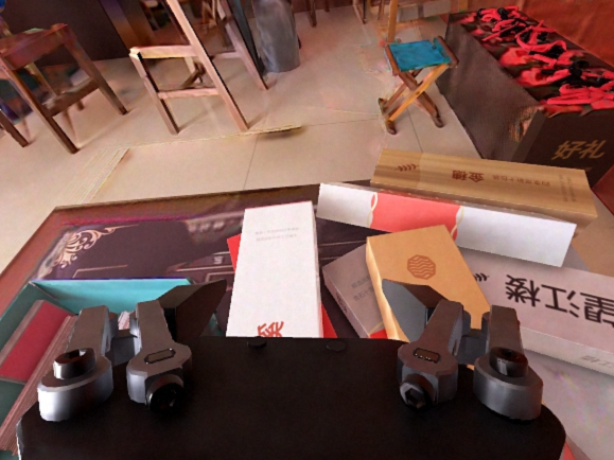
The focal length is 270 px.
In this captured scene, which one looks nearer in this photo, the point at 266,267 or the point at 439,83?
the point at 266,267

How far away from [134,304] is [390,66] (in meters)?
1.311

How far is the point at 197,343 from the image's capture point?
2.73 inches

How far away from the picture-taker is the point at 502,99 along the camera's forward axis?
97.9cm

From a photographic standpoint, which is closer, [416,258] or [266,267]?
[416,258]

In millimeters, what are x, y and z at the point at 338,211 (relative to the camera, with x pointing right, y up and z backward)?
(43, 25, -370)

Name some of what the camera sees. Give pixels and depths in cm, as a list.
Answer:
- brown chair (23, 51): 130.9 cm
- white carton (277, 296): 27.9 cm
- folding stool (397, 60): 120.7 cm
- wooden chair (220, 89): 139.1 cm

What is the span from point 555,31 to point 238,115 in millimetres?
1413

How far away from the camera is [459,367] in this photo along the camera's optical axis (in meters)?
0.061

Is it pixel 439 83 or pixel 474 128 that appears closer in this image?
pixel 474 128

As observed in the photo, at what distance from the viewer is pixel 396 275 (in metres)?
0.272

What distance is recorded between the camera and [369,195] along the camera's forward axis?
35.1 cm

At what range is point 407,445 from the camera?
1.63 inches

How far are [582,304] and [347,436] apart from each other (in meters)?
0.362

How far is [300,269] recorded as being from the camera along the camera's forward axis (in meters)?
0.295

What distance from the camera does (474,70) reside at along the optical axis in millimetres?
1156

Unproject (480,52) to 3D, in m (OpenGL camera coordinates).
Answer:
(0.703, 0.717, -1.098)
